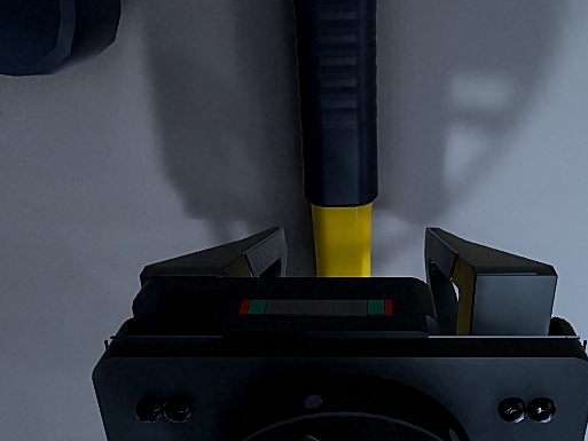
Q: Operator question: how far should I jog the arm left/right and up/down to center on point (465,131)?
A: 43 mm right, 41 mm up.
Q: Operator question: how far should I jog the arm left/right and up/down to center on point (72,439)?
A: 143 mm left, 122 mm down.
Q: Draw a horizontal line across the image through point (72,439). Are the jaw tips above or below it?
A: Above.
